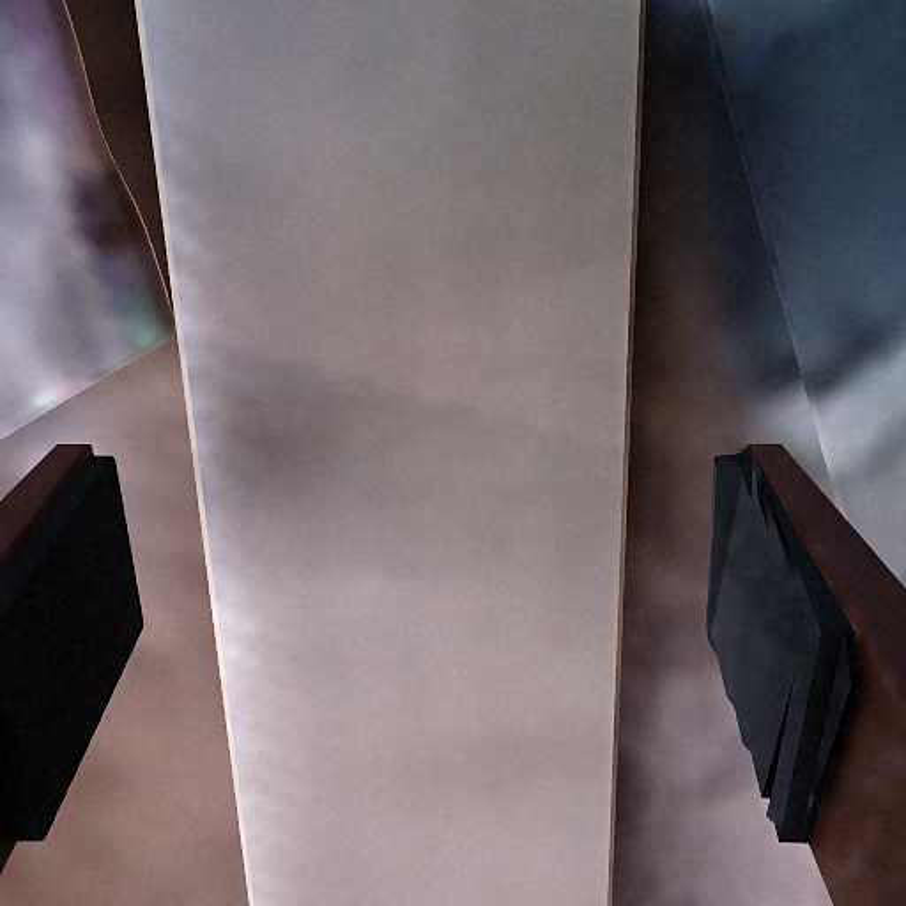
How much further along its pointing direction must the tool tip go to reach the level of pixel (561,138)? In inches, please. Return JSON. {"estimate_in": 1.1}
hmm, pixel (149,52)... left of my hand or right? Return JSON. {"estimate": "left"}
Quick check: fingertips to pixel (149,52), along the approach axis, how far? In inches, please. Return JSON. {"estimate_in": 1.0}
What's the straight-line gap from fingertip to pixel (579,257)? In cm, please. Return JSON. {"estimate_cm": 4.4}
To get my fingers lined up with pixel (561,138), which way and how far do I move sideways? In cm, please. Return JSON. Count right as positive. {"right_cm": 1.8}
